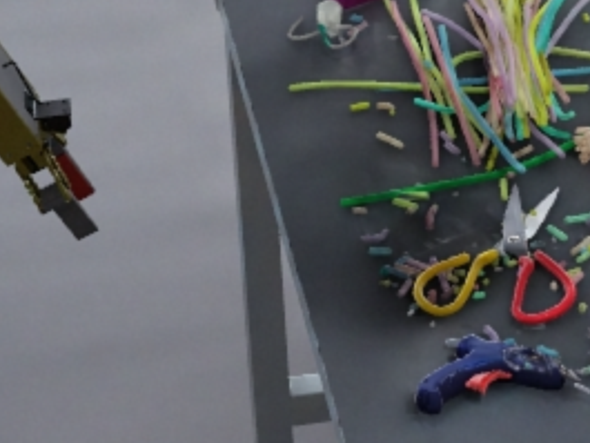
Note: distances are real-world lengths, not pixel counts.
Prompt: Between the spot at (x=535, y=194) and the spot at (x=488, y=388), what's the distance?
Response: About 0.32m.

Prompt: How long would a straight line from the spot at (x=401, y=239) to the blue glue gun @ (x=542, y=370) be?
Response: About 0.28m.

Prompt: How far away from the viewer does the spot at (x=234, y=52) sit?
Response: About 4.75m.

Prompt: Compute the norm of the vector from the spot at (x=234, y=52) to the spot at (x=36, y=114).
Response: About 0.35m.

